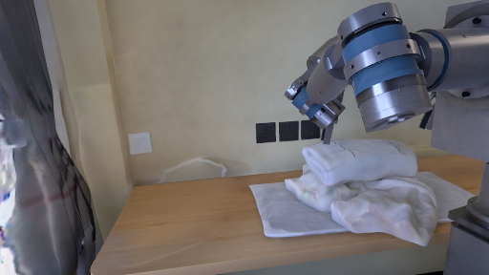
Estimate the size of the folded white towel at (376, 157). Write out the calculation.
Real size ≈ 39.1 cm
Edge pixels: (307, 165), (414, 153)
Size in the image = √((414 − 307)² + (165 − 153)²) = 108 px
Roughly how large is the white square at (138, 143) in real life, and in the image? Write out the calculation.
Real size ≈ 8.7 cm
Edge pixels: (129, 144), (150, 142)
Size in the image = √((150 − 129)² + (144 − 142)²) = 21 px
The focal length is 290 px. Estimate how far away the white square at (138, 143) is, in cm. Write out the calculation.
Distance from the camera = focal length × real size ÷ size in the image = 290 × 8.7 ÷ 21 = 120.1 cm
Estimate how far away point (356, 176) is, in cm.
94.9
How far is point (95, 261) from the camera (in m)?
0.765
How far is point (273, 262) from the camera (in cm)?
75.9
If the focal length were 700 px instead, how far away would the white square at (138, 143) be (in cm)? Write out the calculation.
Distance from the camera = focal length × real size ÷ size in the image = 700 × 8.7 ÷ 21 = 290.0 cm
